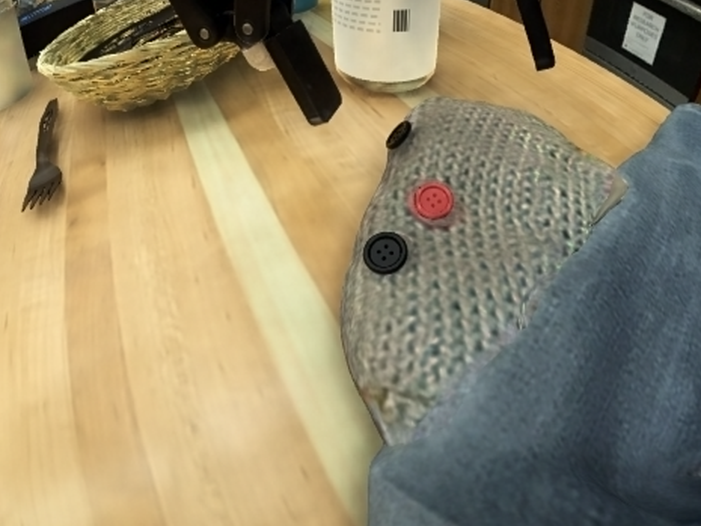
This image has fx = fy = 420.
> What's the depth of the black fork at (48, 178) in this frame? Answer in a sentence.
The estimated depth of the black fork at (48, 178) from the camera is 8.0 inches.
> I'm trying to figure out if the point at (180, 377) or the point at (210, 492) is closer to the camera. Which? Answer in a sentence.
From the camera's viewpoint, the closer of the point at (180, 377) and the point at (210, 492) is the point at (210, 492).
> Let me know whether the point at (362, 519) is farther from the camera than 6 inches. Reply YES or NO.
NO
